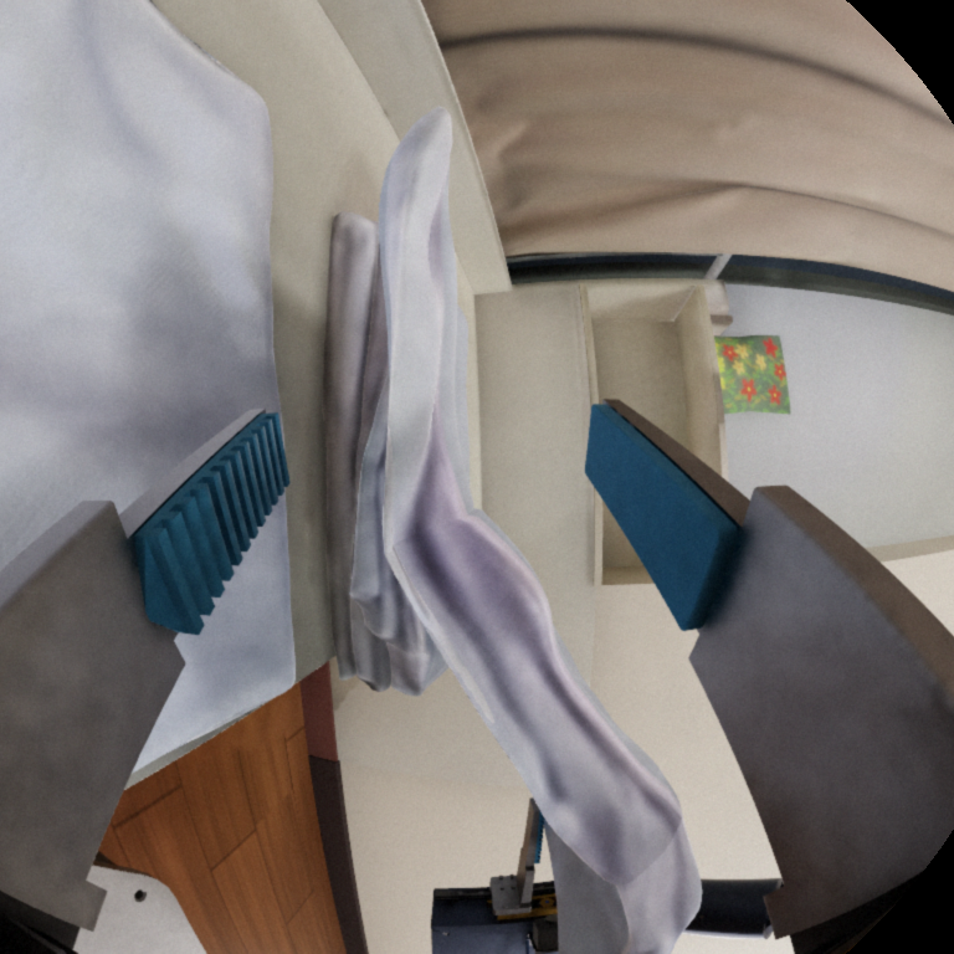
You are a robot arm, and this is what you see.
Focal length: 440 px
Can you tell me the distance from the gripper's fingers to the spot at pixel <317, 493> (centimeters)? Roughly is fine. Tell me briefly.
Approximately 22 cm.
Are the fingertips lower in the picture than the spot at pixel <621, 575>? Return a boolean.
False.
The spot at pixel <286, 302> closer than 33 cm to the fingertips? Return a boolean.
True
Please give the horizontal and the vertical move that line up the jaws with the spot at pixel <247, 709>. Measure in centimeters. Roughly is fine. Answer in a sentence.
The move is 9 cm to the left and 16 cm down.
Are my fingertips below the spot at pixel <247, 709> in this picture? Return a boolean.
False.
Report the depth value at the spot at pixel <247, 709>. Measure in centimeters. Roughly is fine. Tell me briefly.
Depth: 19 cm.
